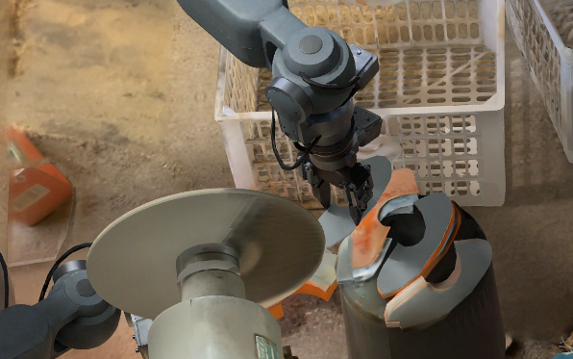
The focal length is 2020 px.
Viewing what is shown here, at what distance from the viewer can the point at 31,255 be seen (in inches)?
114.58

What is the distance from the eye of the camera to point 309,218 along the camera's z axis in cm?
227.4

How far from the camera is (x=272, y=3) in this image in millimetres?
2297

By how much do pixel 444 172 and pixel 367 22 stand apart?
0.869 feet

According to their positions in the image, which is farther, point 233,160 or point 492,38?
point 492,38

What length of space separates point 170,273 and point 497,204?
2.275ft

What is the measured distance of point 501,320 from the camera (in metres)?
2.693

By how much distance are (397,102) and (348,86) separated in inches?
29.01

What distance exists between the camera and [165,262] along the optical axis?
231.1cm

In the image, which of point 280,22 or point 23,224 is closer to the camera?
point 280,22

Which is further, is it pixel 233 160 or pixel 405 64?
pixel 405 64

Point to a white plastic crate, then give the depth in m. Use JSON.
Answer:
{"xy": [489, 115], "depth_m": 2.689}

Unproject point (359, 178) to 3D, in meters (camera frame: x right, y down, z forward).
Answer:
(0.087, -0.001, 2.430)

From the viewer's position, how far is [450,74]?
2.998 m

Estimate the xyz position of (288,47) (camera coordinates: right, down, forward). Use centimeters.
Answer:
(0.3, -14.7, 226.2)

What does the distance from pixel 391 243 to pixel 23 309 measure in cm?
48.3

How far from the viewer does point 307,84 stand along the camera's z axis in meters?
2.255

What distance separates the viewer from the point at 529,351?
8.957 ft
